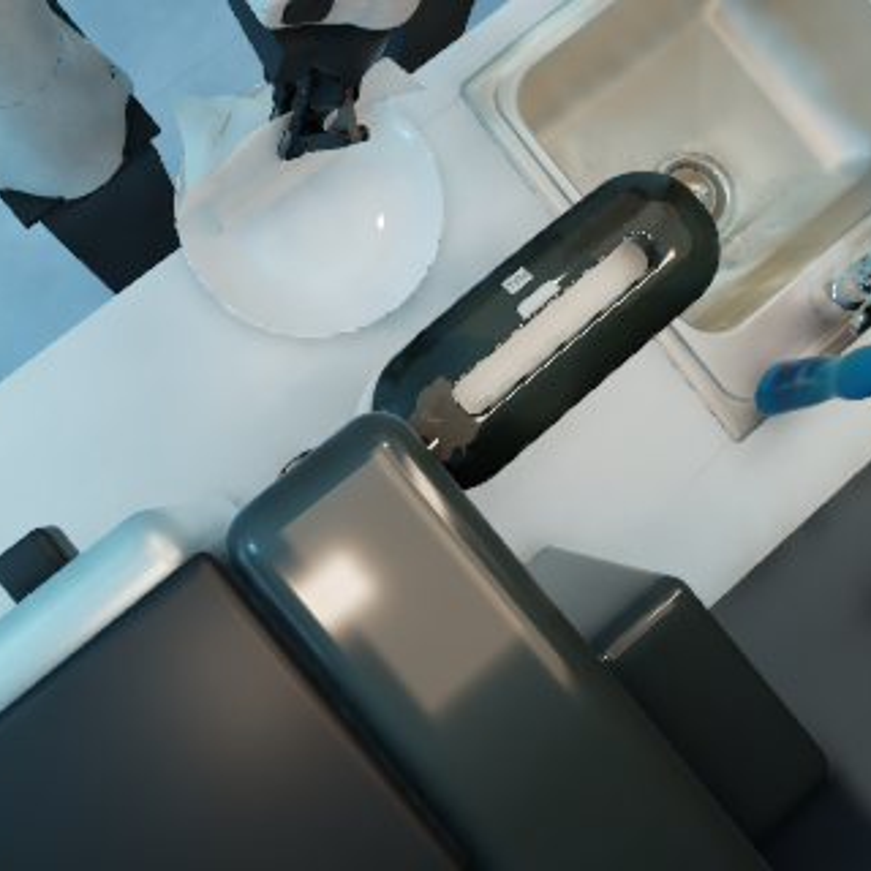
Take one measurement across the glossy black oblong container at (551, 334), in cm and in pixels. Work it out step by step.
Physical size ~ 11.5 cm
Opposite edges: (495, 269), (597, 386)
Apparent size = sqrt((597 - 495)**2 + (386 - 269)**2) = 155 px
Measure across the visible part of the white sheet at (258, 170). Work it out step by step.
Physical size ~ 10.4 cm
Opposite edges: (257, 95), (260, 211)
Apparent size = sqrt((260 - 257)**2 + (211 - 95)**2) = 116 px
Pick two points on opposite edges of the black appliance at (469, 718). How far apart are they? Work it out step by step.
Physical size ~ 12.1 cm
Opposite edges: (400, 775), (576, 631)
Apparent size = sqrt((576 - 400)**2 + (775 - 631)**2) = 227 px
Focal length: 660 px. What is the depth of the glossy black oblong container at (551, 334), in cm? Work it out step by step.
Depth = focal length * physical size / apparent size = 660 * 11.5 / 155 = 49.0 cm
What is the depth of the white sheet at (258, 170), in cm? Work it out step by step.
Depth = focal length * physical size / apparent size = 660 * 10.4 / 116 = 59.2 cm
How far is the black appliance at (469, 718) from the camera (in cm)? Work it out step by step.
Depth = focal length * physical size / apparent size = 660 * 12.1 / 227 = 35.2 cm
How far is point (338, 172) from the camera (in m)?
0.660
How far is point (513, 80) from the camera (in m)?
0.691
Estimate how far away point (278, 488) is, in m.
0.350
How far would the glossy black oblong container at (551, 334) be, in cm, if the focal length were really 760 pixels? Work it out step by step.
Depth = focal length * physical size / apparent size = 760 * 11.5 / 155 = 56.4 cm
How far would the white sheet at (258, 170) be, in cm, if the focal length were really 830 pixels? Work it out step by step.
Depth = focal length * physical size / apparent size = 830 * 10.4 / 116 = 74.4 cm
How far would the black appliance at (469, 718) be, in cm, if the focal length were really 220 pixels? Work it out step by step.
Depth = focal length * physical size / apparent size = 220 * 12.1 / 227 = 11.7 cm
